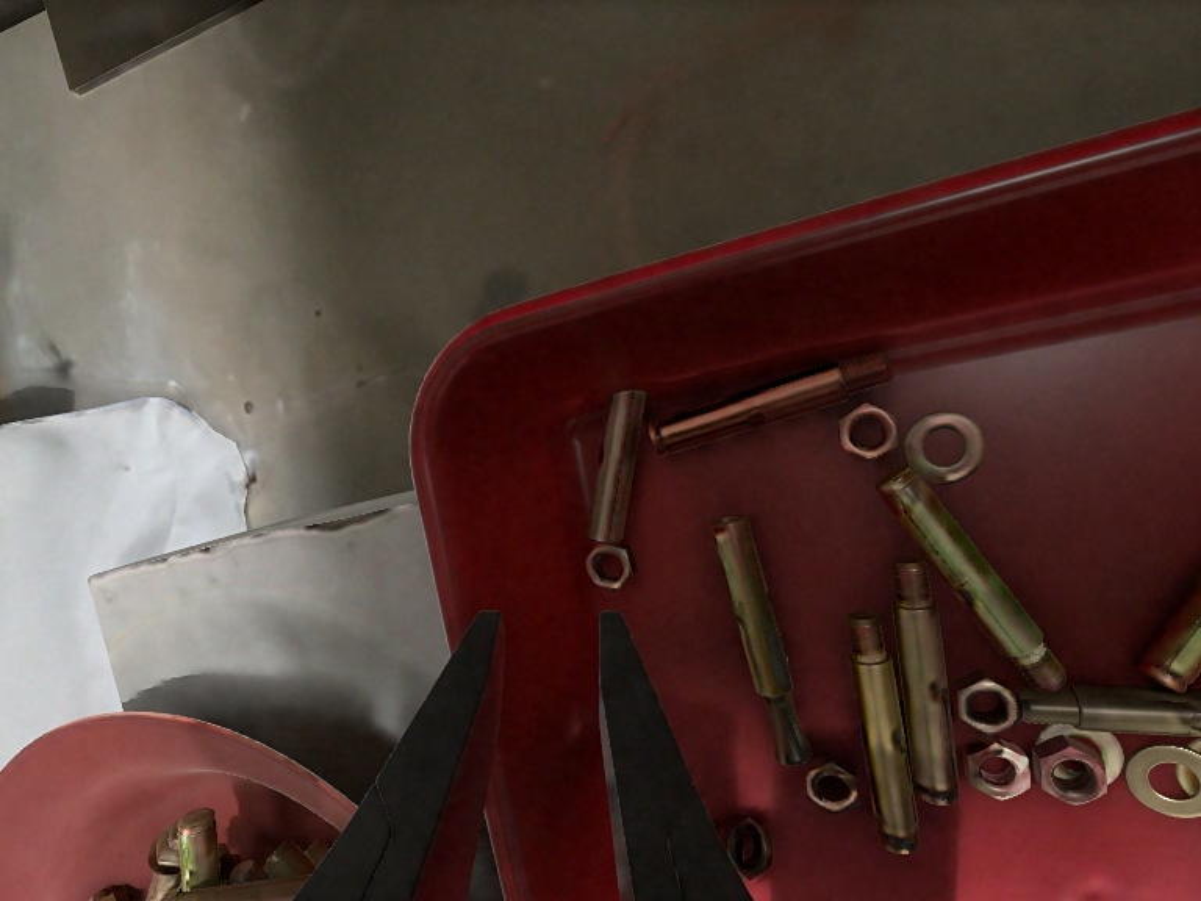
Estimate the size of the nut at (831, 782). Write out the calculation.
Real size ≈ 1.4 cm
Opposite edges: (830, 752), (834, 814)
Size in the image = sqrt((834 - 830)^2 + (814 - 752)^2) = 62 px
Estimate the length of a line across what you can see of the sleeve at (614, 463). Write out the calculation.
Real size ≈ 3.8 cm
Opposite edges: (602, 540), (627, 391)
Size in the image = sqrt((627 - 602)^2 + (540 - 391)^2) = 151 px
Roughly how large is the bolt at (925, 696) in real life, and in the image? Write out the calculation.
Real size ≈ 5.6 cm
Opposite edges: (908, 557), (939, 805)
Size in the image = sqrt((939 - 908)^2 + (805 - 557)^2) = 250 px
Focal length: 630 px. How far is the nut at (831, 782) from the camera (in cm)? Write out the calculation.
Distance = focal length * real size / size in the image = 630 * 1.4 / 62 = 14.2 cm
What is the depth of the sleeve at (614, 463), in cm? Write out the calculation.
Distance = focal length * real size / size in the image = 630 * 3.8 / 151 = 15.9 cm
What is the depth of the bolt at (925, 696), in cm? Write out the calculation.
Distance = focal length * real size / size in the image = 630 * 5.6 / 250 = 14.1 cm
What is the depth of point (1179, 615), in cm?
12.5
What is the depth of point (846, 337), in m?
0.132
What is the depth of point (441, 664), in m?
0.188
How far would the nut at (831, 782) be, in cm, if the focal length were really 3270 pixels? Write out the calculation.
Distance = focal length * real size / size in the image = 3270 * 1.4 / 62 = 73.8 cm
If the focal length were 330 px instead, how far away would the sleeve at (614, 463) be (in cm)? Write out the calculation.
Distance = focal length * real size / size in the image = 330 * 3.8 / 151 = 8.3 cm
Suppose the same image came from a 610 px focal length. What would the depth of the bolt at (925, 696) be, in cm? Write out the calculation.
Distance = focal length * real size / size in the image = 610 * 5.6 / 250 = 13.7 cm
